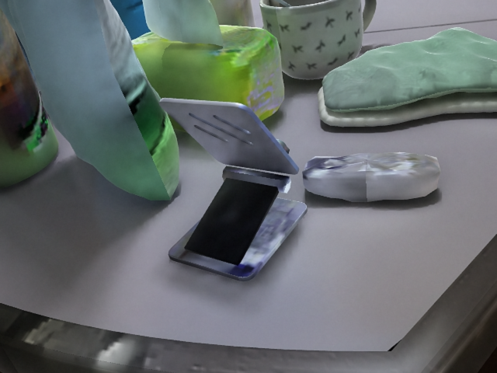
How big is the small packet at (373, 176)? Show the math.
Real span ≈ 7.4 cm
Opposite edges: (303, 179), (439, 175)
Apparent span = √((439 − 303)² + (179 − 175)²) = 136 px
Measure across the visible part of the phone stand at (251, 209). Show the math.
Real span ≈ 6.5 cm
Opposite edges: (210, 271), (276, 174)
Apparent span = √((276 − 210)² + (271 − 174)²) = 117 px
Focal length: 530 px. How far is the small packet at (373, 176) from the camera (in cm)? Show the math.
Depth = focal length × real span / apparent span = 530 × 7.4 / 136 = 28.8 cm
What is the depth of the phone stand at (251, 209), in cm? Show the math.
Depth = focal length × real span / apparent span = 530 × 6.5 / 117 = 29.4 cm
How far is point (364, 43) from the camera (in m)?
0.52
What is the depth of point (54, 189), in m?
0.39
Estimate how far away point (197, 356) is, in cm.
23.2
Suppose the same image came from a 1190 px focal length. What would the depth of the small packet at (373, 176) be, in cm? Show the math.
Depth = focal length × real span / apparent span = 1190 × 7.4 / 136 = 64.8 cm
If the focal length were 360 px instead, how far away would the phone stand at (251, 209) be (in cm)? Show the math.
Depth = focal length × real span / apparent span = 360 × 6.5 / 117 = 20.0 cm
